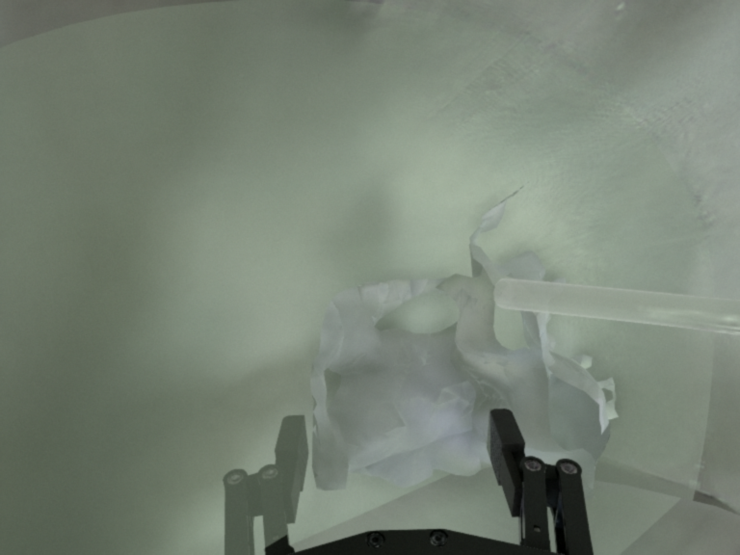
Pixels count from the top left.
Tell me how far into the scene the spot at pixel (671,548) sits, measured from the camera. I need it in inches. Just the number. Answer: 9.3
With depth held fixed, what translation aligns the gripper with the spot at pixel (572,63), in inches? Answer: right: 2.7 / up: 4.9
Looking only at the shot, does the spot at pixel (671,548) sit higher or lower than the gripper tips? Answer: lower
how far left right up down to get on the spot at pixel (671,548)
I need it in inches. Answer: right: 5.5 / down: 3.8
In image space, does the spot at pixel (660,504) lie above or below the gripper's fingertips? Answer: below
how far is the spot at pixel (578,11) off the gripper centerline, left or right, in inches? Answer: right: 2.4
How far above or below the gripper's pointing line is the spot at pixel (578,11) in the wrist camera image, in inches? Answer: up: 5.6
